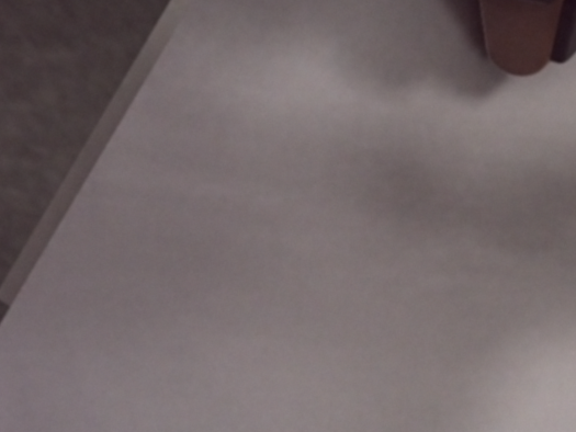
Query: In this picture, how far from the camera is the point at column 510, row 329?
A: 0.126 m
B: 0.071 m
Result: A
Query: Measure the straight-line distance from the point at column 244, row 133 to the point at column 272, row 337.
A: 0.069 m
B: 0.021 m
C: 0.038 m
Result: A
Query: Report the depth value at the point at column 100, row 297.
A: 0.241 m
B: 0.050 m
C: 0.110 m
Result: C
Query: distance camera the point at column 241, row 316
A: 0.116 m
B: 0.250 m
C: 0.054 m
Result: A
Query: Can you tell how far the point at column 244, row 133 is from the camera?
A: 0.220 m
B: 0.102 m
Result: B
